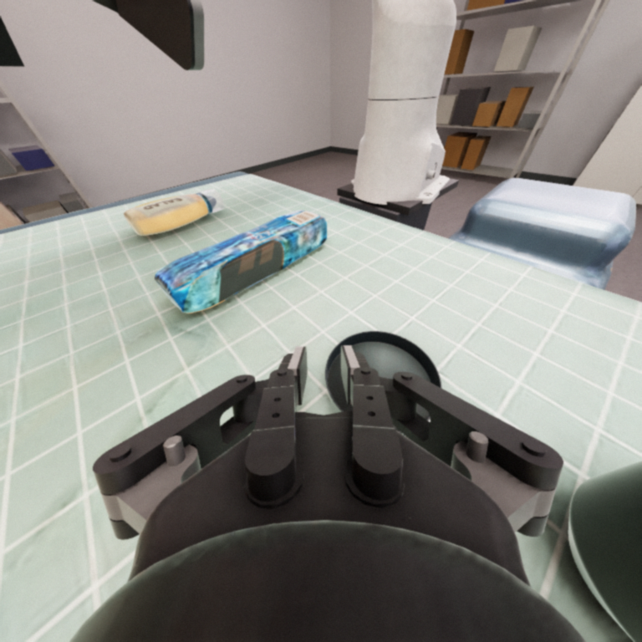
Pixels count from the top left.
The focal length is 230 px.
Fingertips: closer than 86 mm to the blue food package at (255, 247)? (yes/no) No.
side-to-side offset of the point at (412, 5) from fingertips
Tell me briefly. About 108 mm to the right, I think.
you're the gripper. is the squeeze bottle at (145, 219) less than 300 mm from your fingertips? (yes/no) No.
Which way should you move, and how far in each direction, so you point directly at the point at (560, 284)? Tell me briefly. Adjust 266 mm to the right and 41 mm up.
Estimate the camera's range to the point at (415, 279). Tell me briefly. The camera is 272 mm from the point at (415, 279).
Please give the horizontal and the vertical move that line up the jaws with the point at (415, 279). Answer in a sentence. 110 mm to the right and 46 mm up should do it.
How far does the hand have to reach forward to get level with the point at (412, 5)? Tell me briefly. Roughly 225 mm.
What forward advance puts the fingertips level with the point at (560, 284)? Tell me briefly. Something like 120 mm.
